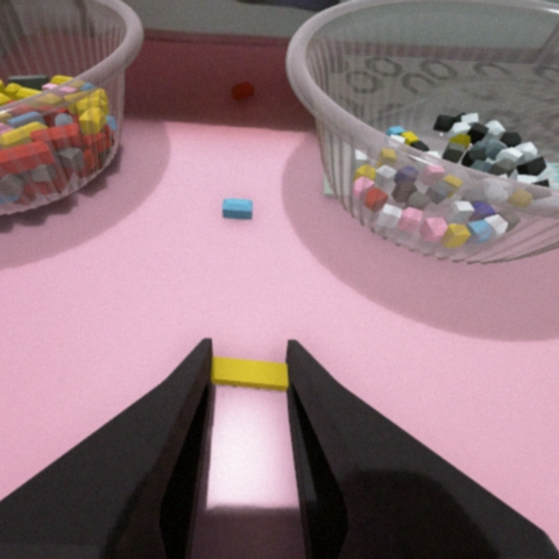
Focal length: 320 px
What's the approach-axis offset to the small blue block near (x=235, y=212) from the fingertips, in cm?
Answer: About 6.6 cm.
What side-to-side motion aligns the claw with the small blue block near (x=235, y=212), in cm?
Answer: It comes to 0.7 cm left.
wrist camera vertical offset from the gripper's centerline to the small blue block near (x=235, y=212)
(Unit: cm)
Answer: Target offset 3.0 cm up.
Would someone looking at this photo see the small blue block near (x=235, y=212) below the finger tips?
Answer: No.
